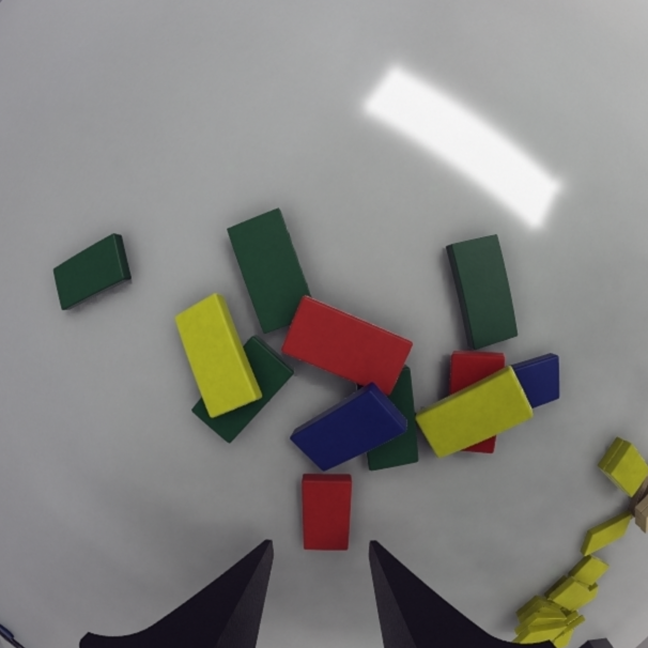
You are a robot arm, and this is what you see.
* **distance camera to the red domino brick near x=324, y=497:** 129 millimeters
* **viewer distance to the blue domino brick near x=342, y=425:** 116 millimeters
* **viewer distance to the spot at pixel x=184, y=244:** 126 millimeters
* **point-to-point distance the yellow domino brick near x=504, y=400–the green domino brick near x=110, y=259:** 165 millimeters
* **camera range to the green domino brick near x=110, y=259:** 119 millimeters
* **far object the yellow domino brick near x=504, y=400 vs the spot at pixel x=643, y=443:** the spot at pixel x=643, y=443
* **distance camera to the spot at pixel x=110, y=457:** 138 millimeters
